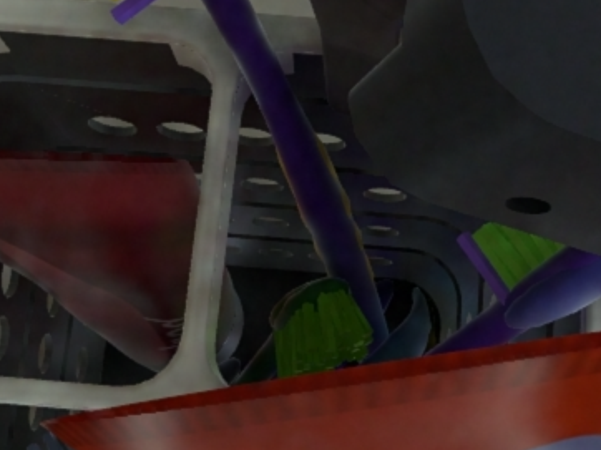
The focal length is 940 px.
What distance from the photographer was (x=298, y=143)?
0.485 ft

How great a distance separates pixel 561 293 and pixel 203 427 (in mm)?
65

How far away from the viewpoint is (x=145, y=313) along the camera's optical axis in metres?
0.190

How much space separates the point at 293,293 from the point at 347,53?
2.83 inches

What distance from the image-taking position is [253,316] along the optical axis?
259 millimetres

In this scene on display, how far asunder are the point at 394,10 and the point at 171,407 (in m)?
0.045

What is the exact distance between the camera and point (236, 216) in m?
0.220

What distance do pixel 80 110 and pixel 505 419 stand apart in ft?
0.393

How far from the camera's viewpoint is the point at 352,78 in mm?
132

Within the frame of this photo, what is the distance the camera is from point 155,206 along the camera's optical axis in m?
0.137

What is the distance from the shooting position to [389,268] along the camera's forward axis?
0.250 meters

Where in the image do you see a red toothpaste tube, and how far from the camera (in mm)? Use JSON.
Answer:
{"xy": [62, 220], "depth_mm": 142}

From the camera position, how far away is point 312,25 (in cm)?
13.9

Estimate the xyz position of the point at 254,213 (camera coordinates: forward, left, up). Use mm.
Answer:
(216, 10, 3)

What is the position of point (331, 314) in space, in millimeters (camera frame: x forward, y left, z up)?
(179, -6, -17)
